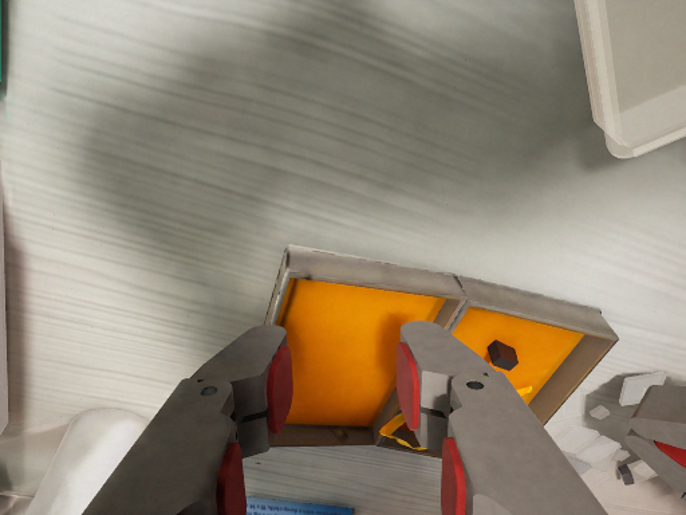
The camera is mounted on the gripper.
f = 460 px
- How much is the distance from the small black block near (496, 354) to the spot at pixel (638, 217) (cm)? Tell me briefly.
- roughly 13.5 cm
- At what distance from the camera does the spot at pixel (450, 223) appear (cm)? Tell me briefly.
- Around 30.6 cm.
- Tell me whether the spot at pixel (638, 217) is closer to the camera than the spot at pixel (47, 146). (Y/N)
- N.
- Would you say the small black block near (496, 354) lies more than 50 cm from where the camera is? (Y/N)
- N.
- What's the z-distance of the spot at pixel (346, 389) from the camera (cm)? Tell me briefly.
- The depth is 37.4 cm.
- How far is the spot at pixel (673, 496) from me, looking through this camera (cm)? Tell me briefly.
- 53.2 cm, roughly.
